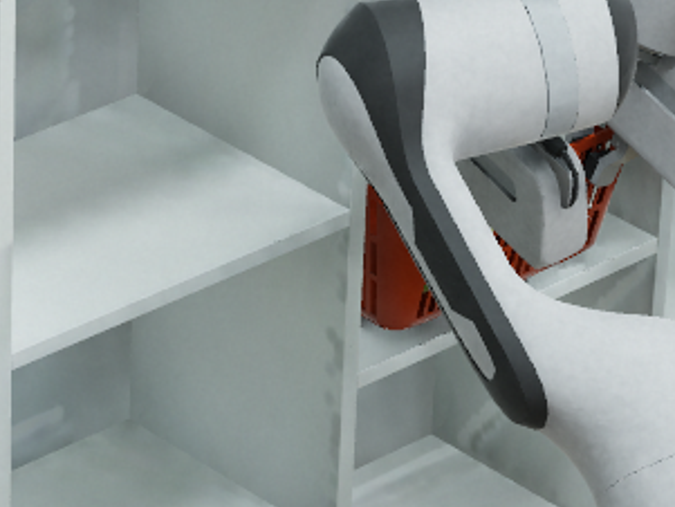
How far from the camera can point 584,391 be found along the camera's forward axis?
9.266 feet

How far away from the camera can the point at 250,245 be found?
3.03 m

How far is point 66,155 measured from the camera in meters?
3.12

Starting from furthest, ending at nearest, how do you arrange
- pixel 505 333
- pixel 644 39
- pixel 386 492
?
pixel 386 492
pixel 644 39
pixel 505 333

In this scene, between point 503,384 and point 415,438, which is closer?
point 503,384

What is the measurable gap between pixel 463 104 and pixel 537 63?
0.05 meters

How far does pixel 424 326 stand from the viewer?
319.7 centimetres

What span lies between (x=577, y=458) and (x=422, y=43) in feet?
0.81

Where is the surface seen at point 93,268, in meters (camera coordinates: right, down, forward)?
(-0.143, 0.009, 3.004)

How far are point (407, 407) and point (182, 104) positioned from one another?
45.3 cm

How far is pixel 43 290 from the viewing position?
9.773ft

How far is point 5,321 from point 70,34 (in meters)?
0.32

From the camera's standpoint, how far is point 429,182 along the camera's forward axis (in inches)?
112.38

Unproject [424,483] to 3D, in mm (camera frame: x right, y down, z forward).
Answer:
(59, 156, 3488)

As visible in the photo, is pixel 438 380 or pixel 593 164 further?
pixel 438 380

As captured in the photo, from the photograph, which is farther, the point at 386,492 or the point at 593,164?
the point at 386,492

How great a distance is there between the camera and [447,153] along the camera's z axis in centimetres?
286.6

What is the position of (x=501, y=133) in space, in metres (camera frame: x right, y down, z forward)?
(0.092, -0.068, 2.891)

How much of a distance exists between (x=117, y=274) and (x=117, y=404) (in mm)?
344

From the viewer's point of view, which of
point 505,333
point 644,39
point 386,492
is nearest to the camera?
point 505,333

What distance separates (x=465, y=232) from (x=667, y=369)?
13.6cm

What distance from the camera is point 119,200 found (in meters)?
3.08

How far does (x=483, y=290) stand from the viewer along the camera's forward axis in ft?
9.31
